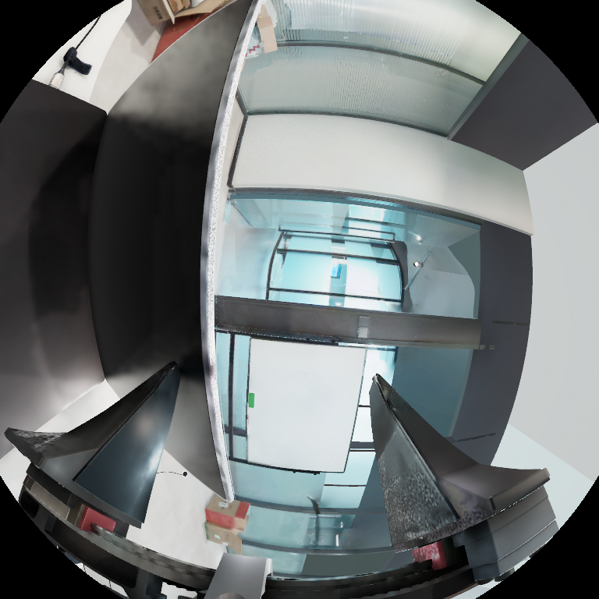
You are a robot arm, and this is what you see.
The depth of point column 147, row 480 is 0.063m.
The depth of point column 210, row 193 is 0.075m.
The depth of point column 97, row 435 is 0.048m.
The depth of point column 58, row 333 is 0.150m.
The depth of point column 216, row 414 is 0.097m.
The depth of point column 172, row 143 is 0.084m.
